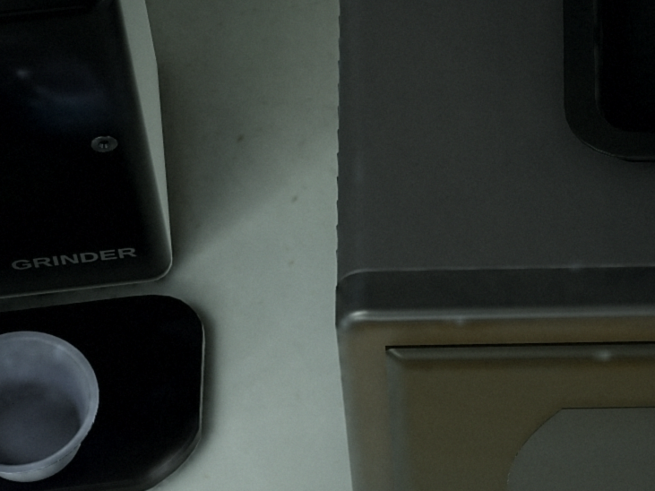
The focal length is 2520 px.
please estimate depth for the spot at column 64, row 171 Answer: 1.191 meters
please estimate depth for the plastic cup @ column 27, row 389 Answer: 1.236 meters
How far from the spot at column 138, row 103 is the plastic cup @ column 27, row 389? Answer: 0.165 meters
Compute the depth of the spot at column 93, row 403 in camera coordinates. Answer: 1.192 meters
